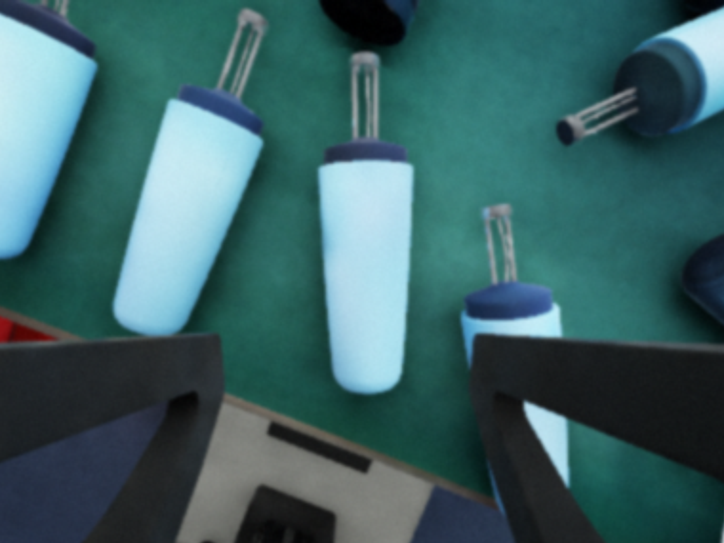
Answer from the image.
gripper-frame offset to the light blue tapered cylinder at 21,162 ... 0.122 metres left, 0.042 metres up, 0.077 metres forward
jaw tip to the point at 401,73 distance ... 0.137 metres
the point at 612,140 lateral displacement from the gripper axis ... 0.112 metres right
